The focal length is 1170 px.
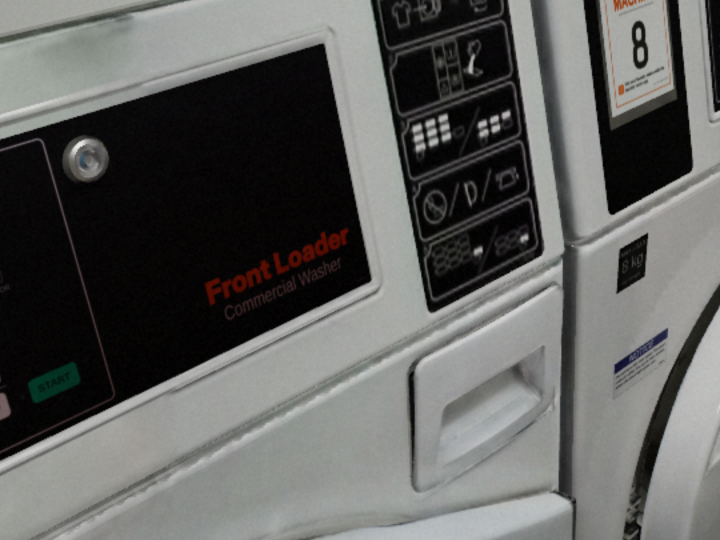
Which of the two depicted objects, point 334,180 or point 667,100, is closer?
point 334,180

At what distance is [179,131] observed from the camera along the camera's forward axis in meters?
0.558

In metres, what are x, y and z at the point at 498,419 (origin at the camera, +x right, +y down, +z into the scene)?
(0.091, 0.099, 0.772)

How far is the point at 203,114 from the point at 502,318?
253 mm

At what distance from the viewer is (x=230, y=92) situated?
574mm

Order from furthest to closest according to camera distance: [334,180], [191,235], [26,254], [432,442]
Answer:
[432,442] > [334,180] > [191,235] > [26,254]

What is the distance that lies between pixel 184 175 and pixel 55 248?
0.241 ft

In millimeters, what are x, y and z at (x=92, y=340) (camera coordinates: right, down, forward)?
(-121, 32, 540)

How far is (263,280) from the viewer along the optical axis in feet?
1.968

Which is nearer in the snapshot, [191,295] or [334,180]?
[191,295]

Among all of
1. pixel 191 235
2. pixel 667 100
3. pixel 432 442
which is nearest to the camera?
pixel 191 235

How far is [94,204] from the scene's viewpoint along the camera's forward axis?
20.97 inches

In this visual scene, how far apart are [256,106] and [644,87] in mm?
334

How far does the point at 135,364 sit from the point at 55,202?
87 millimetres

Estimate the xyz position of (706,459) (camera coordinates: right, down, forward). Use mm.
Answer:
(270, 148, 906)

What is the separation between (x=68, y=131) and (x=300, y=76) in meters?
0.132

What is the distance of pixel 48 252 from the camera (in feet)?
1.709

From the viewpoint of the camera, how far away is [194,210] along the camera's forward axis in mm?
568

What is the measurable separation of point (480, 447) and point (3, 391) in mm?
341

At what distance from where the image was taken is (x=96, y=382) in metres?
0.544

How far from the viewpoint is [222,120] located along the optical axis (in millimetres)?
573

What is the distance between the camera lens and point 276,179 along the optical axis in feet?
1.963

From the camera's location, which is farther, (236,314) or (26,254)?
(236,314)
